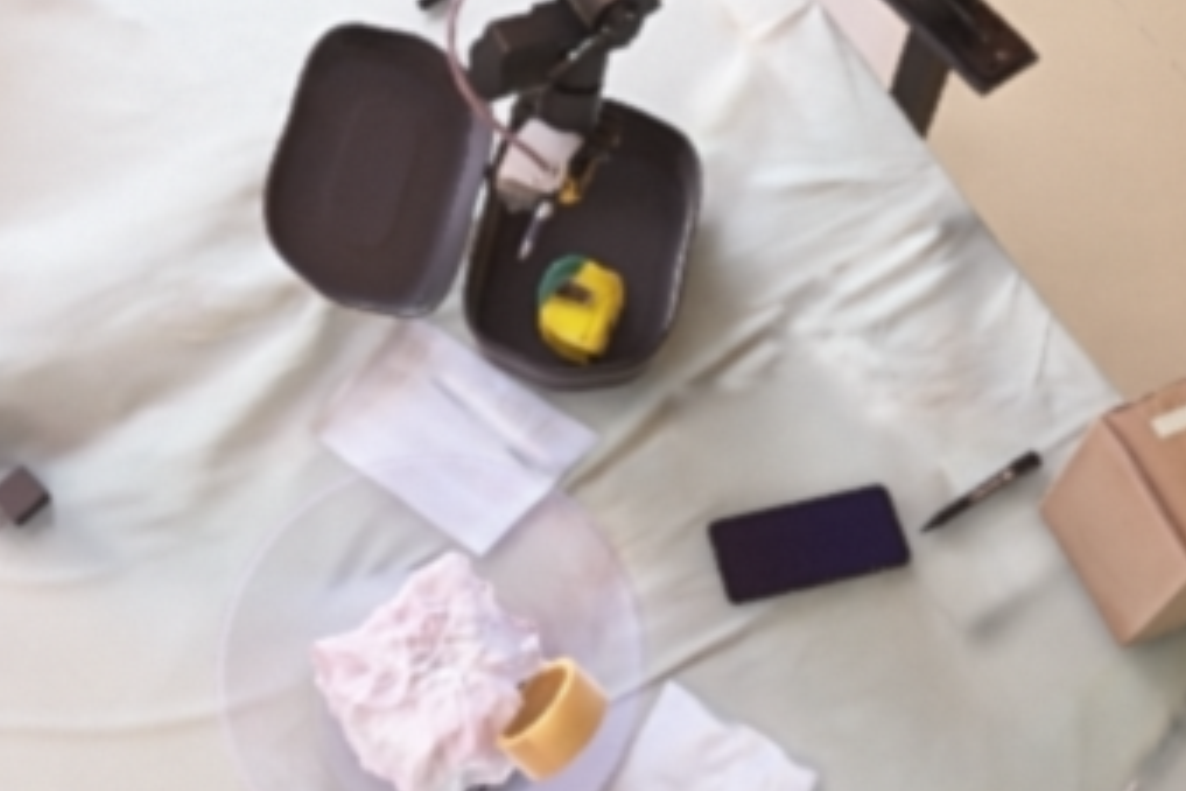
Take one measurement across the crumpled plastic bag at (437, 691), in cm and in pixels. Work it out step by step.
Physical span ≈ 17.2 cm
Edges: (357, 750), (532, 623)
Span in pixels = √((532 − 357)² + (750 − 623)²) = 216 px
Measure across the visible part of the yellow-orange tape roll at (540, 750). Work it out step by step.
Physical span ≈ 8.6 cm
Edges: (512, 759), (592, 679)
Span in pixels = √((592 − 512)² + (759 − 679)²) = 113 px
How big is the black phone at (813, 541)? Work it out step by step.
Physical span ≈ 16.8 cm
Edges: (717, 564), (899, 522)
Span in pixels = √((899 − 717)² + (564 − 522)²) = 187 px
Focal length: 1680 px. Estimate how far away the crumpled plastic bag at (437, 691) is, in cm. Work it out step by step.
Depth = focal length × physical span / span in pixels = 1680 × 17.2 / 216 = 133.8 cm
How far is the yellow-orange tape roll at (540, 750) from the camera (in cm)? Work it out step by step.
Depth = focal length × physical span / span in pixels = 1680 × 8.6 / 113 = 127.9 cm
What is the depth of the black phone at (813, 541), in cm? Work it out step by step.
Depth = focal length × physical span / span in pixels = 1680 × 16.8 / 187 = 150.9 cm
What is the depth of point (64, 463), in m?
1.542
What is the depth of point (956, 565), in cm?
149.1
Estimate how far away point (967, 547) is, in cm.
150.2
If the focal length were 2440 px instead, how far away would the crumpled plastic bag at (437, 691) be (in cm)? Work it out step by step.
Depth = focal length × physical span / span in pixels = 2440 × 17.2 / 216 = 194.3 cm
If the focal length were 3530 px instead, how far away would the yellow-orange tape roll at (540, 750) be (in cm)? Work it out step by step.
Depth = focal length × physical span / span in pixels = 3530 × 8.6 / 113 = 268.7 cm
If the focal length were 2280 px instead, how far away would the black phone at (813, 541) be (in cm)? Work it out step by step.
Depth = focal length × physical span / span in pixels = 2280 × 16.8 / 187 = 204.8 cm
